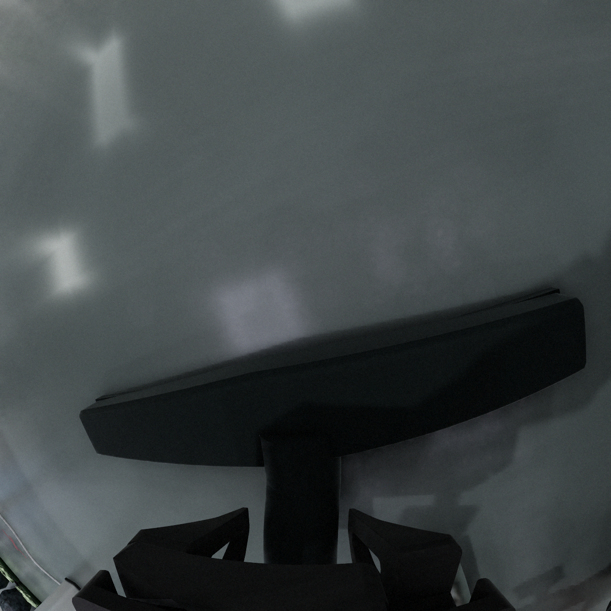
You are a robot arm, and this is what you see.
Q1. Is the separation between the black floor nozzle at (364, 411) and the camera under 30 centimeters?
A1. yes

Q2. Which of the point at (448, 383) and the point at (149, 473) is the camera farther from? Reply in plain English.
A2. For the point at (448, 383) versus the point at (149, 473), the deeper object is the point at (149, 473).

Q3. need distance the point at (477, 153) to the black floor nozzle at (364, 411)
Reply in plain English.
A3. The estimated distance from the black floor nozzle at (364, 411) to the point at (477, 153) is 12.1 centimeters.

Q4. Measured from the camera, is the point at (411, 184) farther than the point at (481, 365)?
A4. yes

Q5. what is distance of the point at (283, 281) to the camera
Reply in plain English.
A5. The point at (283, 281) lies at roughly 13.8 centimeters from the camera.

